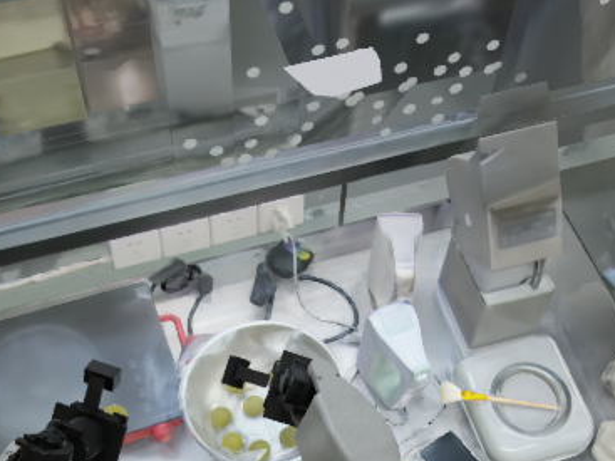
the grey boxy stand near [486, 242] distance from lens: 1.6 metres
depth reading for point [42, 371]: 1.7 metres
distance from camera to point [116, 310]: 1.7 metres
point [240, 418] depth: 1.6 metres
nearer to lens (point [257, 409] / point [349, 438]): Point [349, 438]
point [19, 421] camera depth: 1.6 metres
